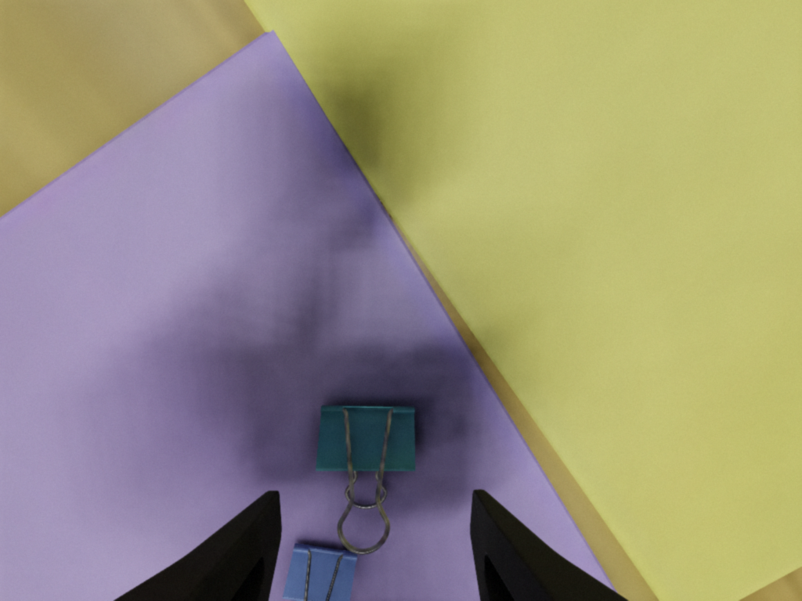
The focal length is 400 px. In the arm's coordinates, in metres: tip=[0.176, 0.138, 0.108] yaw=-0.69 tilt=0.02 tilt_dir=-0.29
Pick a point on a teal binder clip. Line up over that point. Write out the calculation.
Teal binder clip: pixel (368, 440)
Spot straight below the gripper: (377, 444)
Gap right in the image ≈ -0.003 m
Gap up in the image ≈ 0.001 m
Image right, in the arm's axes = (cos(yaw), sin(yaw)) = (cos(-0.69), sin(-0.69)) = (0.771, -0.637)
Image up, in the arm's axes = (-sin(yaw), cos(yaw)) = (0.637, 0.771)
Move = gap right × image right + gap up × image up = -0.003 × (0.771, -0.637) + 0.001 × (0.637, 0.771) = (-0.002, 0.003) m
New position = tip + move = (0.176, 0.138) + (-0.002, 0.003) = (0.174, 0.141) m
Length of the move = √((-0.002)² + 0.003²) = 0.004 m
Lined up before moving (within 0.02 m)? 0.004 < 0.02, so yes
